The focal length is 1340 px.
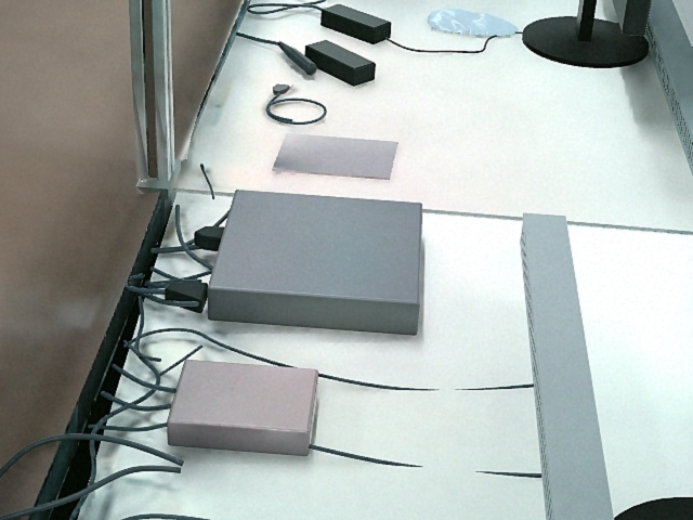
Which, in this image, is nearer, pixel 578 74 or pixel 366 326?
pixel 366 326

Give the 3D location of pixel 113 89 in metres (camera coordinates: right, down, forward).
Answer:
(-0.325, -0.238, 1.863)

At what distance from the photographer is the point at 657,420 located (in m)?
1.29

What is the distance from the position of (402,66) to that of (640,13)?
1.261 ft

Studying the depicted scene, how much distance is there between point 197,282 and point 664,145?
2.431 ft

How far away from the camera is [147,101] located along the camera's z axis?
156.5 cm

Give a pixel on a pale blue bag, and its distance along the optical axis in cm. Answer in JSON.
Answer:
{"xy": [443, 23], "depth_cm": 215.6}

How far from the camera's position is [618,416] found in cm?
129.3

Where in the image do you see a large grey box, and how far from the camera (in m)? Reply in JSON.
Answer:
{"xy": [300, 257], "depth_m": 1.438}

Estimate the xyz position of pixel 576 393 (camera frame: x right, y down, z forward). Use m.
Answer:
(0.216, 0.125, 1.253)

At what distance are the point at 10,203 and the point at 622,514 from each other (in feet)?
2.65

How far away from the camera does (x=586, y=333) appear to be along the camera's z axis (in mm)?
1415

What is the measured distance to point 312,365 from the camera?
134.1 centimetres

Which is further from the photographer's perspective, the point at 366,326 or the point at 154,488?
the point at 366,326

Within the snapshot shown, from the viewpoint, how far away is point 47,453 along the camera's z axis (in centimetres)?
117.6

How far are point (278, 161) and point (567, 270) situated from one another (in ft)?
1.46

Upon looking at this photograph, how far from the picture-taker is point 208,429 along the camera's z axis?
1206mm

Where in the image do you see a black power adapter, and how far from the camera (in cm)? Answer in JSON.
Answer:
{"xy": [338, 60], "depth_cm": 195.0}

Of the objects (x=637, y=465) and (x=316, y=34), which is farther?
(x=316, y=34)

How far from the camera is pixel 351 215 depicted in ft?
5.00
